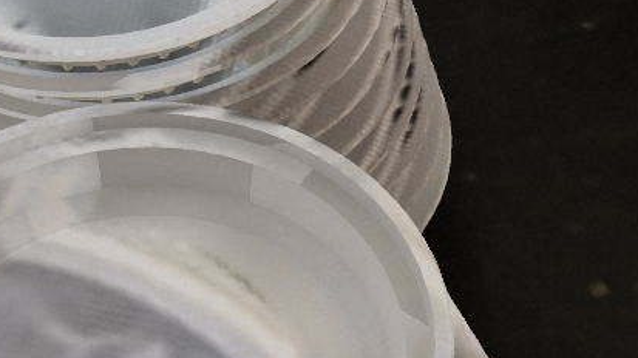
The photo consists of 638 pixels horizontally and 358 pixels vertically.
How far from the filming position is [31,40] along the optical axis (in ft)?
2.42

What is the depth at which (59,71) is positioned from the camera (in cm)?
78.2

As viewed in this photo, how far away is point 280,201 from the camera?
28.23 inches

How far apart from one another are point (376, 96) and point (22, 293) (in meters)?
0.16

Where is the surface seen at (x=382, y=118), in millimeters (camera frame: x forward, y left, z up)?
(839, -21, 20)

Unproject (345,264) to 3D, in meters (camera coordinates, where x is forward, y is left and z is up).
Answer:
(0.708, -0.007, -0.024)

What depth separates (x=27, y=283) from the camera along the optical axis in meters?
0.71

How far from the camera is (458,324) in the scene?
708mm

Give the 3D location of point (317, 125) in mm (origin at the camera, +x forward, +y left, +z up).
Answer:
(796, 0, 17)

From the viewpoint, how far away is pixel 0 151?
715 mm

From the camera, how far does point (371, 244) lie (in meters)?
0.70

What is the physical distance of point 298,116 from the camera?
79.7 centimetres

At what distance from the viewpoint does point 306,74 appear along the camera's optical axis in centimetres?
78.8
